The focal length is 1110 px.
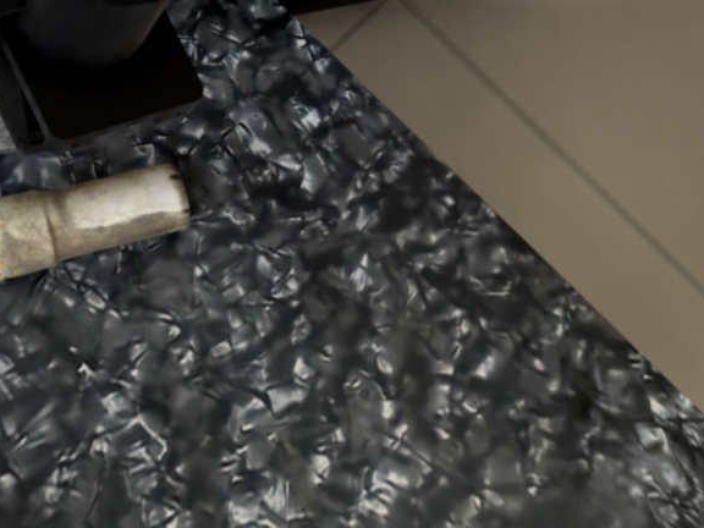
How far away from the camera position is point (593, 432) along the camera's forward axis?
0.62 meters

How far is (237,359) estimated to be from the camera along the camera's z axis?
0.58 metres

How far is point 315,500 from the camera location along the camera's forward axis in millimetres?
574

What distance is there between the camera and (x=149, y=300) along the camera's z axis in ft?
1.89

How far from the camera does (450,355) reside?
0.61m

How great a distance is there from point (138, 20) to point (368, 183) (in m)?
0.25

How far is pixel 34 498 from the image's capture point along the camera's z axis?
54.0cm

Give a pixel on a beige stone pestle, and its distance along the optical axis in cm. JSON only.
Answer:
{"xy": [159, 208], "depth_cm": 55.4}

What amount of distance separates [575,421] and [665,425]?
5.6 cm

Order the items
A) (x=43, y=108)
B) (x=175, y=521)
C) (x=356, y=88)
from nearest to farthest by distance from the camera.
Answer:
1. (x=43, y=108)
2. (x=175, y=521)
3. (x=356, y=88)

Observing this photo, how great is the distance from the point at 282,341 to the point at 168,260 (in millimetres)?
74

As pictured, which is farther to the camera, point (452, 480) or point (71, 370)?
point (452, 480)

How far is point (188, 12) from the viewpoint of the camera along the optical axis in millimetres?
618

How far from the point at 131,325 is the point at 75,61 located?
0.20 metres

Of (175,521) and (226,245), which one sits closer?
(175,521)

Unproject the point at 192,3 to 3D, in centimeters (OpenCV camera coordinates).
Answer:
(-8.9, -14.5, 62.0)

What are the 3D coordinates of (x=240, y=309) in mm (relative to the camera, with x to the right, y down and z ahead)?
(-59, 24, 587)

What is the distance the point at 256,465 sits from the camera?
570 millimetres
